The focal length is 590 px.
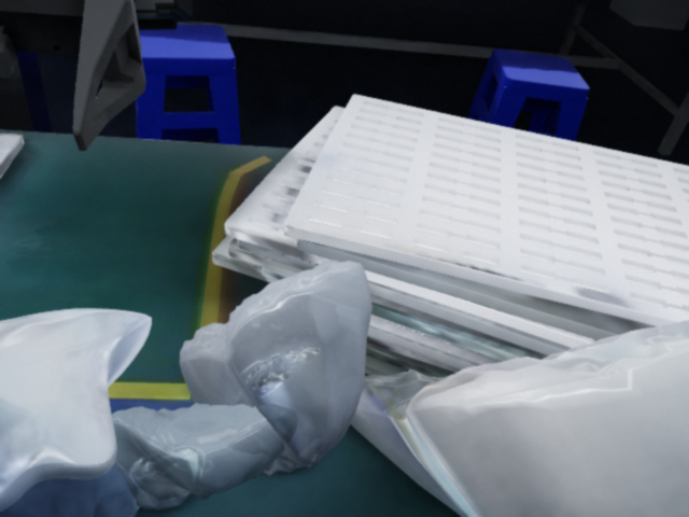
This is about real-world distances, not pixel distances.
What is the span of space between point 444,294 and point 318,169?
5.84 inches

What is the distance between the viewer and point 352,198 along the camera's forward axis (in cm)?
45.1

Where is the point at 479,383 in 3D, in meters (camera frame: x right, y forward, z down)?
(0.059, 0.256, 0.055)

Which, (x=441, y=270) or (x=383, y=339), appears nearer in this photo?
(x=441, y=270)

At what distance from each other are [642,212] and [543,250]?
0.421 feet

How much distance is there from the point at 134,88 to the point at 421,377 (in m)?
0.263

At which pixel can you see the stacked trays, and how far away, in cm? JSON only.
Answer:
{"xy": [405, 195], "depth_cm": 46.5}

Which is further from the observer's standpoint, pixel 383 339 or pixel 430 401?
pixel 383 339

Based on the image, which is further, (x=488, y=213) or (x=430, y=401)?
(x=488, y=213)

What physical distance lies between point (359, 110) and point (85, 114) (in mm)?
333

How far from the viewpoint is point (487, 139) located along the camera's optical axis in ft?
1.894

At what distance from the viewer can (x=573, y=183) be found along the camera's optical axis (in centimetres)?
52.4

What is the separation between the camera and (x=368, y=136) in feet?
1.762

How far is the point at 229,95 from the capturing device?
1.742 metres

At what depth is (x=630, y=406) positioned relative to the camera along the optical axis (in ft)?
0.791

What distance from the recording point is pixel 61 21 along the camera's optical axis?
33.9 cm

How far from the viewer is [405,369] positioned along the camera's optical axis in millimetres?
479

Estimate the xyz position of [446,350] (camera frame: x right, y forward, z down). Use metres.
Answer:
(0.079, 0.455, 0.071)
